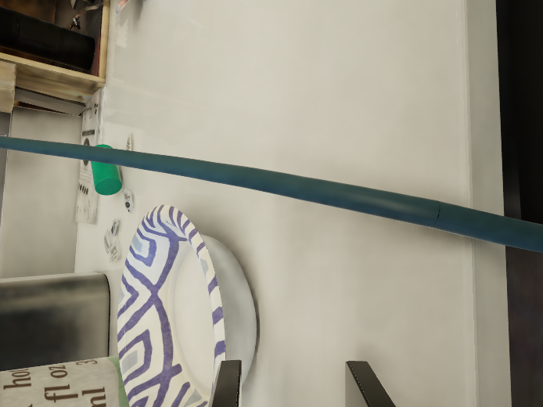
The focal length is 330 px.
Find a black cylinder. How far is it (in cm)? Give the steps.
Position in the image: (72, 45)
Edges: (26, 53), (38, 18)
Apparent size = sqrt((38 - 26)**2 + (53 - 18)**2) = 37 px
Actual size ~ 5.2 cm
Depth = focal length * actual size / apparent size = 330 * 5.2 / 37 = 46.4 cm
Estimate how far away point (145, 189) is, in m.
0.334
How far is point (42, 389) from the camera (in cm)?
22.2
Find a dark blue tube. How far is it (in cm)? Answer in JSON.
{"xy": [347, 196], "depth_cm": 10.6}
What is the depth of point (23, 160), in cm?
51.9
